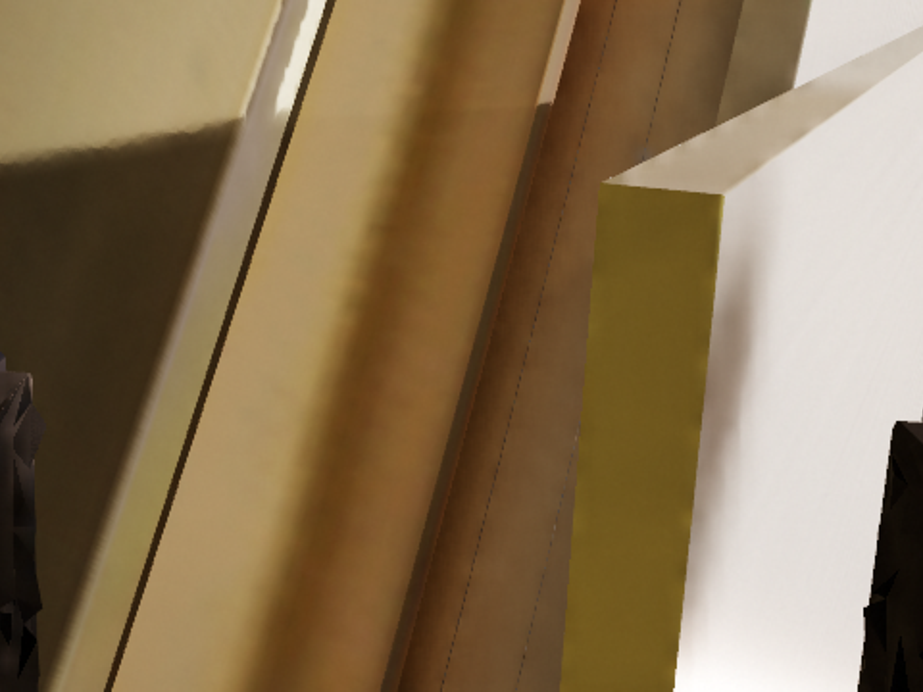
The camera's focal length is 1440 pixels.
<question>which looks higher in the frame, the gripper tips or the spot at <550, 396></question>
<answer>the spot at <550, 396></answer>
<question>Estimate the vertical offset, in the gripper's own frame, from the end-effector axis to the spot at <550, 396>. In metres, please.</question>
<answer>0.017 down</answer>
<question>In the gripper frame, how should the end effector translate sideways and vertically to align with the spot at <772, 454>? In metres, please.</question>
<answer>0.034 right; 0.011 down</answer>
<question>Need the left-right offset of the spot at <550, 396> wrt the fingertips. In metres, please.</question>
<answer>0.014 right</answer>
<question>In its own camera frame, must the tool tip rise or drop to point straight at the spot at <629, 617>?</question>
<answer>down</answer>
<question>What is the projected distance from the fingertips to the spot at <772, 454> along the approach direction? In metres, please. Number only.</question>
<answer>0.063</answer>
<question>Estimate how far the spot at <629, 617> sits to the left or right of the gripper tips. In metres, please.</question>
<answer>0.015 right</answer>
